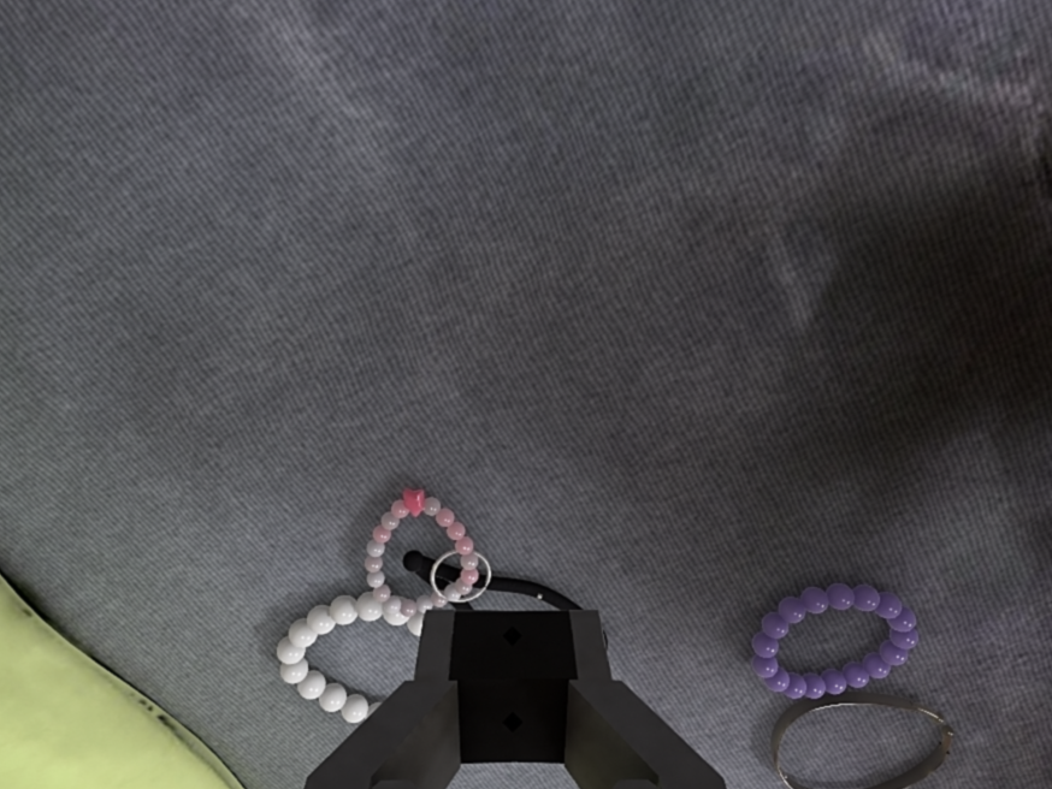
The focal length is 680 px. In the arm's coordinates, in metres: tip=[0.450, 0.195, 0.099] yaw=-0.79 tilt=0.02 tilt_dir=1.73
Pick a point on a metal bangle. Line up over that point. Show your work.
Metal bangle: at (890, 701)
Where the gripper would land: (513, 381)
Gap right in the picture ≈ 0.153 m
Gap up in the picture ≈ -0.135 m
Picture right, in the arm's axes = (cos(yaw), sin(yaw)) = (cos(-0.79), sin(-0.79)) = (0.704, -0.710)
Picture up, in the arm's axes = (-sin(yaw), cos(yaw)) = (0.710, 0.704)
Move = gap right × picture right + gap up × picture up = 0.153 × (0.704, -0.710) + (-0.135) × (0.710, 0.704) = (0.012, -0.204) m
Target = tip + move = (0.450, 0.195) + (0.012, -0.204) = (0.462, -0.009) m
Distance to move = √(0.012² + (-0.204)²) = 0.204 m
Lined up to begin with (within 0.02 m)? 0.204 ≥ 0.02, so no
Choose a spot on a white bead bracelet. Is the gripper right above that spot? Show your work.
White bead bracelet: at (296, 662)
Where the gripper would land: (513, 381)
Gap right in the picture ≈ -0.086 m
Gap up in the picture ≈ -0.116 m
Picture right, in the arm's axes = (cos(yaw), sin(yaw)) = (cos(-0.79), sin(-0.79)) = (0.704, -0.710)
Picture up, in the arm's axes = (-sin(yaw), cos(yaw)) = (0.710, 0.704)
Move = gap right × picture right + gap up × picture up = -0.086 × (0.704, -0.710) + (-0.116) × (0.710, 0.704) = (-0.143, -0.021) m
Target = tip + move = (0.450, 0.195) + (-0.143, -0.021) = (0.307, 0.174) m
Distance to move = √((-0.143)² + (-0.021)²) = 0.145 m
Lined up (within 0.02 m)? 0.145 ≥ 0.02, so no
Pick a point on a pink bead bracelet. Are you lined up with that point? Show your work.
Pink bead bracelet: at (447, 516)
Where the gripper would land: (513, 381)
Gap right in the picture ≈ -0.023 m
Gap up in the picture ≈ -0.047 m
Picture right, in the arm's axes = (cos(yaw), sin(yaw)) = (cos(-0.79), sin(-0.79)) = (0.704, -0.710)
Picture up, in the arm's axes = (-sin(yaw), cos(yaw)) = (0.710, 0.704)
Move = gap right × picture right + gap up × picture up = -0.023 × (0.704, -0.710) + (-0.047) × (0.710, 0.704) = (-0.050, -0.017) m
Target = tip + move = (0.450, 0.195) + (-0.050, -0.017) = (0.400, 0.178) m
Distance to move = √((-0.050)² + (-0.017)²) = 0.053 m
Lined up (within 0.02 m)? 0.053 ≥ 0.02, so no
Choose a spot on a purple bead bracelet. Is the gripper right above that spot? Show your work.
Purple bead bracelet: at (787, 683)
Where the gripper would land: (513, 381)
Gap right in the picture ≈ 0.107 m
Gap up in the picture ≈ -0.120 m
Picture right, in the arm's axes = (cos(yaw), sin(yaw)) = (cos(-0.79), sin(-0.79)) = (0.704, -0.710)
Picture up, in the arm's axes = (-sin(yaw), cos(yaw)) = (0.710, 0.704)
Move = gap right × picture right + gap up × picture up = 0.107 × (0.704, -0.710) + (-0.120) × (0.710, 0.704) = (-0.010, -0.160) m
Target = tip + move = (0.450, 0.195) + (-0.010, -0.160) = (0.440, 0.035) m
Distance to move = √((-0.010)² + (-0.160)²) = 0.160 m
Lined up (within 0.02 m)? 0.160 ≥ 0.02, so no
